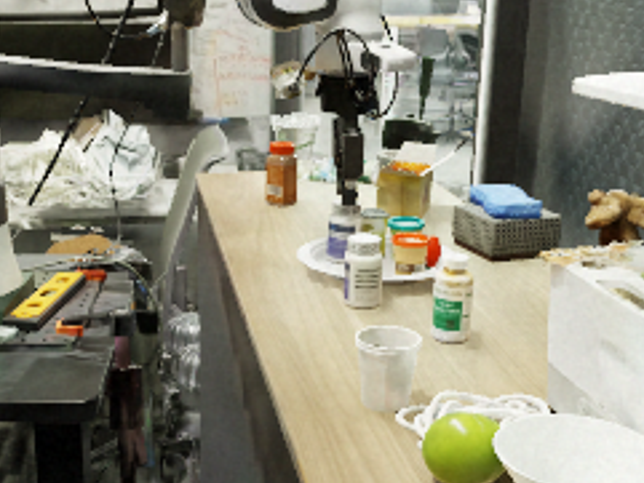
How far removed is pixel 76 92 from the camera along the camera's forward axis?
0.802 meters

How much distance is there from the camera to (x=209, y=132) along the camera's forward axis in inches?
109.23

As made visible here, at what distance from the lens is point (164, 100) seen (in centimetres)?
81.0

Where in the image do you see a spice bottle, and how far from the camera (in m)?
(281,182), 1.625 m

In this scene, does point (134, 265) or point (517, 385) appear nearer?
point (517, 385)

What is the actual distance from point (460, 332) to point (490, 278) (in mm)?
254

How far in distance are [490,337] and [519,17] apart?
71.8 cm

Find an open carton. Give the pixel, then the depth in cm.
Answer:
[402,201], 154.8 cm

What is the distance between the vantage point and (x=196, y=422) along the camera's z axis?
2.239 m

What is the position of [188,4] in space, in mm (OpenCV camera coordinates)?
(-111, -197, 800)

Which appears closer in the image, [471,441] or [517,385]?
[471,441]

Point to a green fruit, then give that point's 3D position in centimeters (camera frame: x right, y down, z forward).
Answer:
(450, 436), at (9.7, 14.8, 73.3)

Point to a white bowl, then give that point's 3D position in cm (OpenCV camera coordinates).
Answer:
[575,473], at (19.6, 18.1, 75.7)

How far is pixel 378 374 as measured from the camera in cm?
87.8

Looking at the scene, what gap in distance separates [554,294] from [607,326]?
0.304 ft

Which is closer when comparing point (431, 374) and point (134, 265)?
point (431, 374)

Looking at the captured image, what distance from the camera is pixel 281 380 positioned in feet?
3.129

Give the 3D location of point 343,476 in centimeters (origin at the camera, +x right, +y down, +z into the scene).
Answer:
(1.7, 19.0, 77.5)

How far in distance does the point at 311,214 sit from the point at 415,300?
1.445 feet

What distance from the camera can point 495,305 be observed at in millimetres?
1189

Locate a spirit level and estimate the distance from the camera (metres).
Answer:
[25, 316], 1.187 metres

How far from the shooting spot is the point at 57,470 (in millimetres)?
1313
